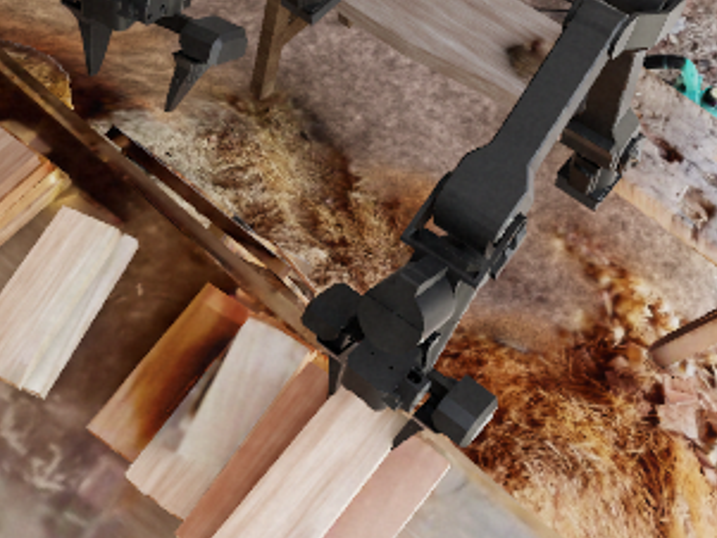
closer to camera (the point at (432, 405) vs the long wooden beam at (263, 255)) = point at (432, 405)
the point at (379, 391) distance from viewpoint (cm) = 82.1
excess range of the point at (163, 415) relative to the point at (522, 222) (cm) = 28.0
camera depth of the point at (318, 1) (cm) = 132.2
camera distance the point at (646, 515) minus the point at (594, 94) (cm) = 64.8
